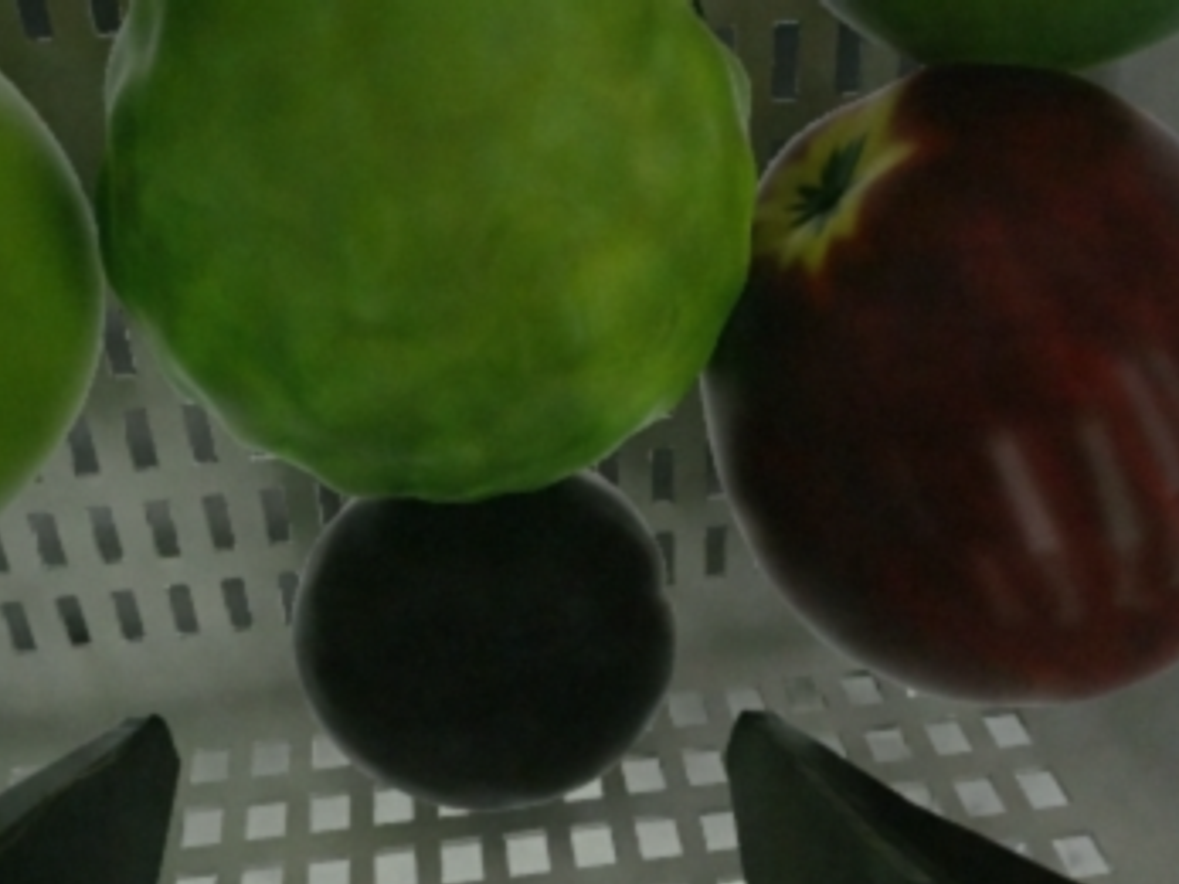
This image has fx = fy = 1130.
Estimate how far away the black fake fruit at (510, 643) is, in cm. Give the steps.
Physical span ≈ 5.5 cm
Edges: (296, 670), (675, 624)
Span in the image = √((675 − 296)² + (670 − 624)²) = 382 px
Depth = focal length × physical span / span in the image = 1130 × 5.5 / 382 = 16.3 cm
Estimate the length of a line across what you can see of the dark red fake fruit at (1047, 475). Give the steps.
Physical span ≈ 8.0 cm
Edges: (859, 99), (1149, 679)
Span in the image = √((1149 − 859)² + (679 − 99)²) = 648 px
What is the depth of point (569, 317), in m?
0.113
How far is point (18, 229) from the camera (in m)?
0.119
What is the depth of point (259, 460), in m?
0.188
